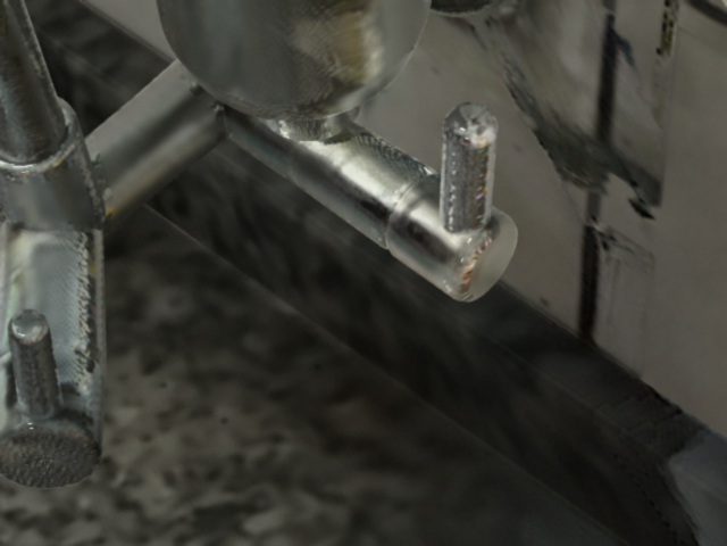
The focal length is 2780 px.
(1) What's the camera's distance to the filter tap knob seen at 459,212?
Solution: 607 mm
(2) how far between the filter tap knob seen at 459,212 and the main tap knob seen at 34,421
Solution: 103 mm
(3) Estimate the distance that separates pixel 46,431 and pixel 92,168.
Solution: 65 mm
